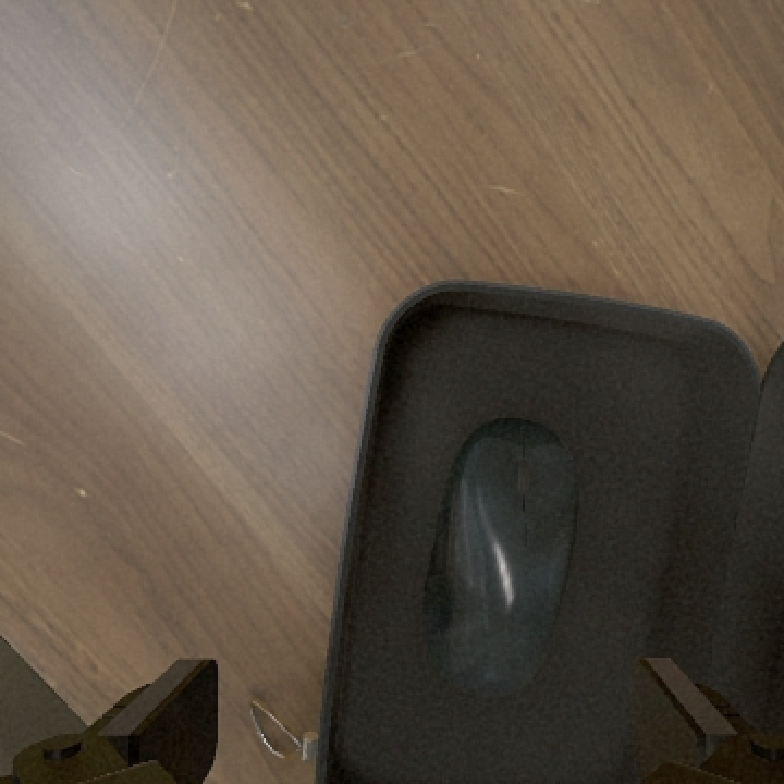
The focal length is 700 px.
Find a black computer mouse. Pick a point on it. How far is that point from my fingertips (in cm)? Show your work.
Where the fingertips would meet: pixel (425, 694), depth ~ 15.0 cm
Black computer mouse: pixel (491, 504), depth ~ 28.7 cm
Ahead = object depth - fingertip depth = 28.7 - 15.0 = 13.7 cm
Right of the fingertips ~ 2.3 cm
Down from the fingertips ~ -1.9 cm
Total distance = sqrt(ahead**2 + right**2 + down**2) = sqrt(13.7**2 + 2.3**2 + (-1.9)**2) = 14.0 cm
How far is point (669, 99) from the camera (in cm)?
31.5
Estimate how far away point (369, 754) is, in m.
0.323
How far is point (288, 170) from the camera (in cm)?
29.2
